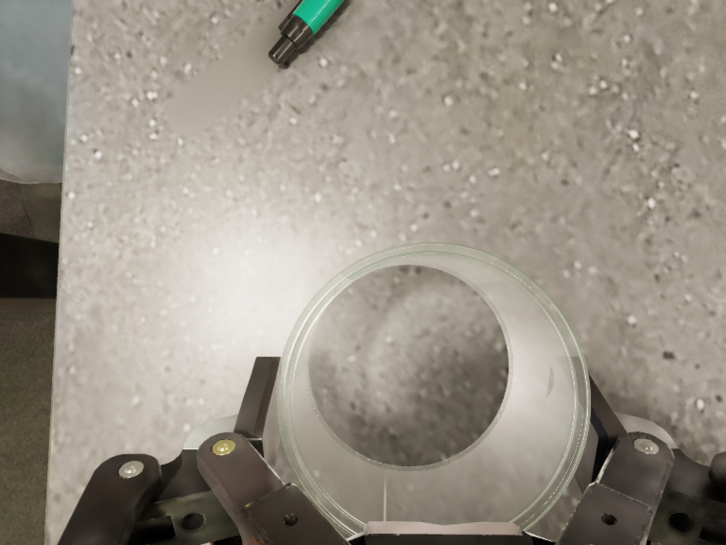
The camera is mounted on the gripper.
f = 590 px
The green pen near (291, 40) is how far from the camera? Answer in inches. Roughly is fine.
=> The green pen near (291, 40) appears at a camera distance of 9 inches.
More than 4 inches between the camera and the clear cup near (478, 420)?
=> yes
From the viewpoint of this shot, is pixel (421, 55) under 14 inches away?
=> yes
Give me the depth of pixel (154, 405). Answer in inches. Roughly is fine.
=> The z-distance from the camera to pixel (154, 405) is 9 inches.
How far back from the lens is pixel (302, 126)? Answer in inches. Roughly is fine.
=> In camera coordinates, pixel (302, 126) has a depth of 9 inches.
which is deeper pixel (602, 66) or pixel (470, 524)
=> Between pixel (602, 66) and pixel (470, 524), the greater distance from the camera belongs to pixel (602, 66).
